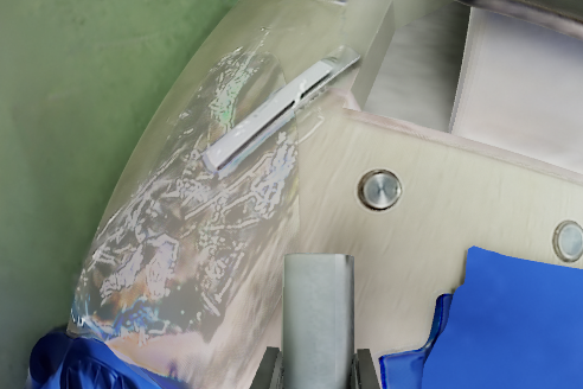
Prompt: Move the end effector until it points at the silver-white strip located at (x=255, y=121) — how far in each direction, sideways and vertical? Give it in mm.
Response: 47mm to the left, then 92mm up

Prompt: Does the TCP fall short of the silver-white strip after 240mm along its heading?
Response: no

